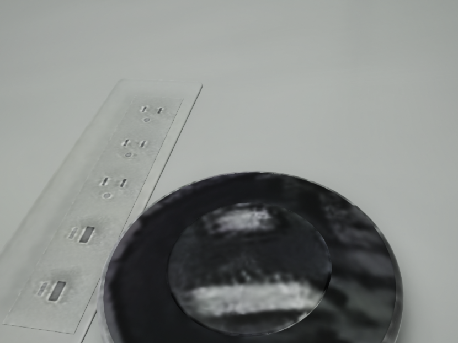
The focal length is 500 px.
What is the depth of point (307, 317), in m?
0.200
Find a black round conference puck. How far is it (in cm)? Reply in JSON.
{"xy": [240, 300], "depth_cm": 20.5}
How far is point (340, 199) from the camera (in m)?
0.252
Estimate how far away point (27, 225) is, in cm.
28.7
